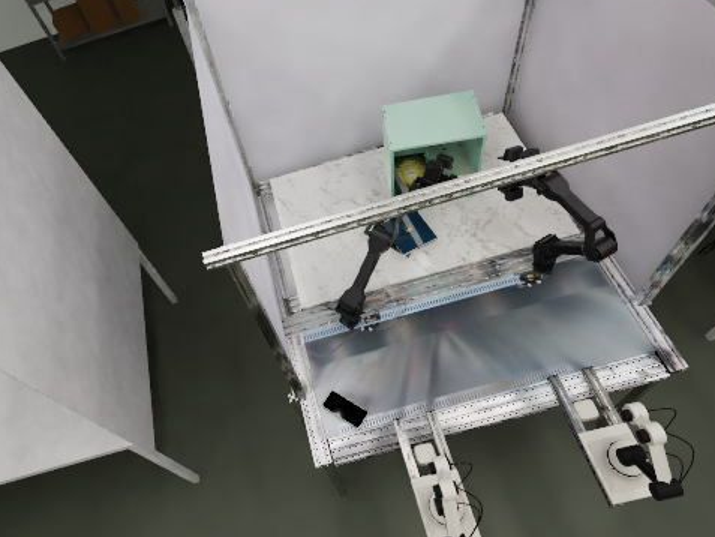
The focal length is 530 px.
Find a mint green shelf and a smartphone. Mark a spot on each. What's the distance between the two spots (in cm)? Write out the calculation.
Mint green shelf: pixel (465, 120), depth ≈ 193.9 cm
Smartphone: pixel (339, 404), depth ≈ 182.6 cm
Difference across the image ≈ 112.3 cm
Depth difference = 193.9 − 182.6 = 11.3 cm
Total distance = √(difference across the image² + depth difference²) = √(112.3² + 11.3²) = 112.9 cm
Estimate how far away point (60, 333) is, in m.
1.614
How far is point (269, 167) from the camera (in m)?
2.409
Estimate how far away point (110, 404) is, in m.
1.811
